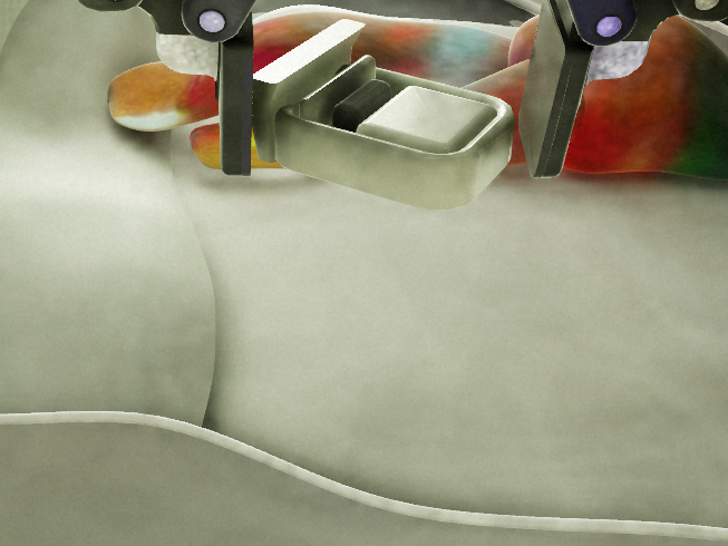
Work out which of the small rectangular holder at (387, 154) and point (217, 159) is closer to the camera.
the small rectangular holder at (387, 154)
What distance separates point (697, 47) from the camera? I need it in centimeters.
33.6 cm
I'd like the distance from the camera to point (66, 423). I need it in centimeters.
24.9 cm
Can you tell how far point (485, 354) is from the camera? I need it in centimeters.
28.4 cm
I wonder if point (308, 31) is further away from the camera than point (401, 473).
yes
From the small rectangular holder at (387, 154), how far is point (217, 159)? I need it in centimeters.
10.5 cm
What is the distance between point (308, 31) and point (546, 31), measured point to point? I need it in centimeters.
10.8 cm
If I'm looking through this camera, how far away is point (546, 31)? I need it in centimeters.
23.8 cm
